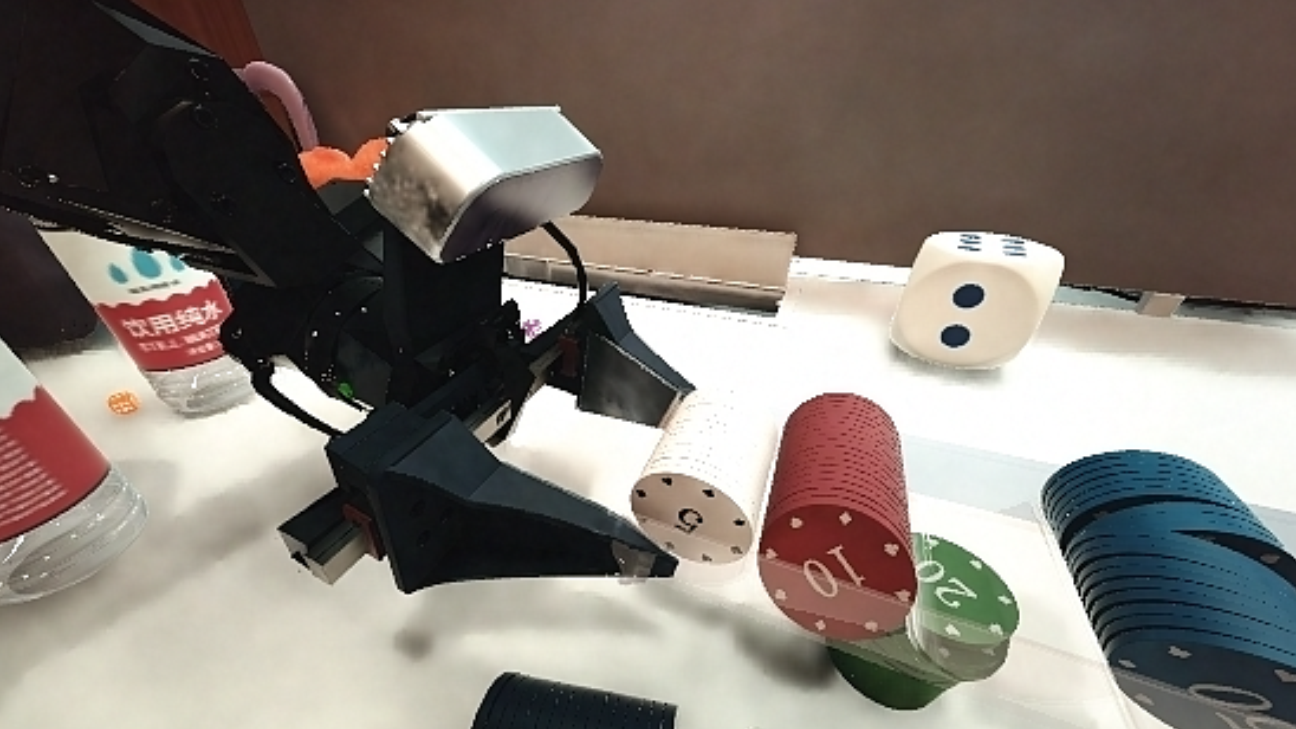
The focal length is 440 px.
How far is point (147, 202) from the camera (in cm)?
12.9
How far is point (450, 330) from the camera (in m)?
0.161
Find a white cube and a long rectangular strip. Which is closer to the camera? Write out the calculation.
White cube: at (982, 292), depth: about 30.2 cm
Long rectangular strip: at (757, 266), depth: about 47.8 cm
Compare the depths: 30.2 < 47.8
Closer: white cube
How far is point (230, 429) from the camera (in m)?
0.295
